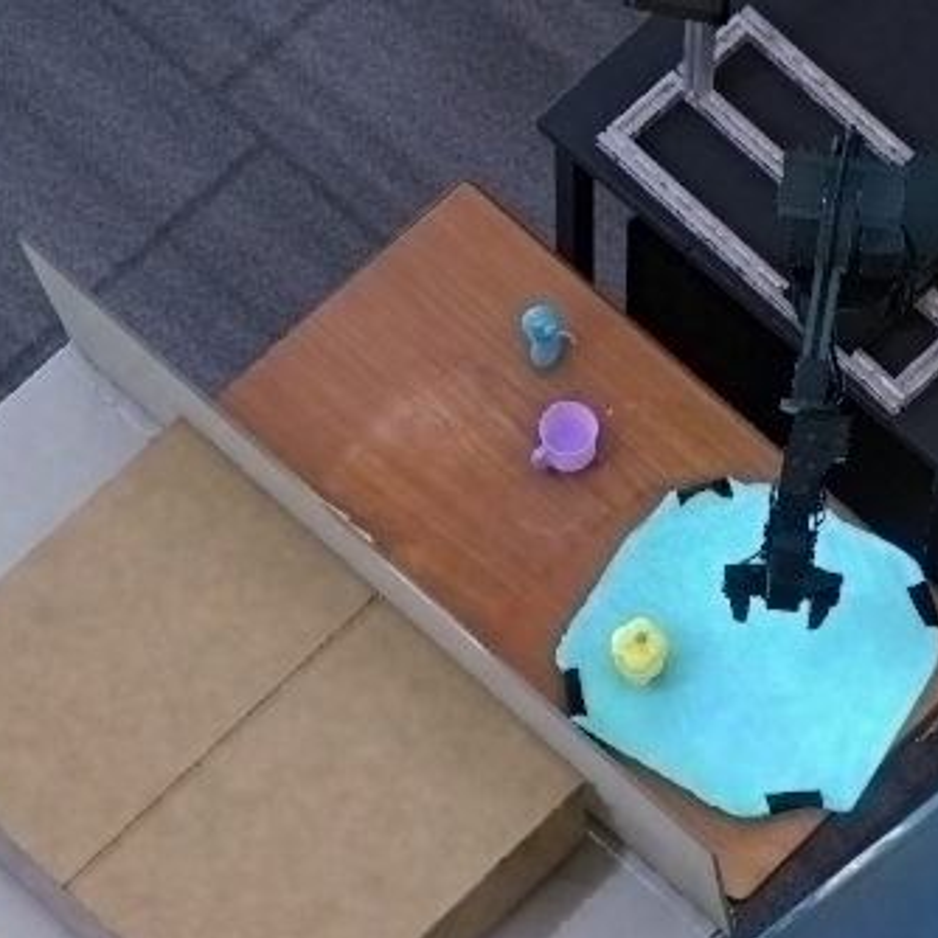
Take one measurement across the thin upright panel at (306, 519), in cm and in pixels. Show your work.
Real size ~ 83.4 cm
Endpoints: (39, 279), (726, 897)
Size in pixels = sqrt((726 - 39)**2 + (897 - 279)**2) = 924 px
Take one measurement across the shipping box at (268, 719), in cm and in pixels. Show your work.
Real size ~ 39.8 cm
Endpoints: (70, 932), (384, 597)
Size in pixels = sqrt((384 - 70)**2 + (932 - 597)**2) = 459 px
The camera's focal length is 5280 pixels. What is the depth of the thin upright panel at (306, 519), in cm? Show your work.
Distance = focal length * real size / size in pixels = 5280 * 83.4 / 924 = 476.6 cm
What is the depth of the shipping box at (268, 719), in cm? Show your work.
Distance = focal length * real size / size in pixels = 5280 * 39.8 / 459 = 457.8 cm
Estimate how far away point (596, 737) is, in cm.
458.3
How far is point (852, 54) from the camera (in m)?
4.86
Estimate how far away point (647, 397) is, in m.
4.70
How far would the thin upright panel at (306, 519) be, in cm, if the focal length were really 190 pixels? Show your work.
Distance = focal length * real size / size in pixels = 190 * 83.4 / 924 = 17.1 cm
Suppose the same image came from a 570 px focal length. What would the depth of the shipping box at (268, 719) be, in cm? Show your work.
Distance = focal length * real size / size in pixels = 570 * 39.8 / 459 = 49.4 cm
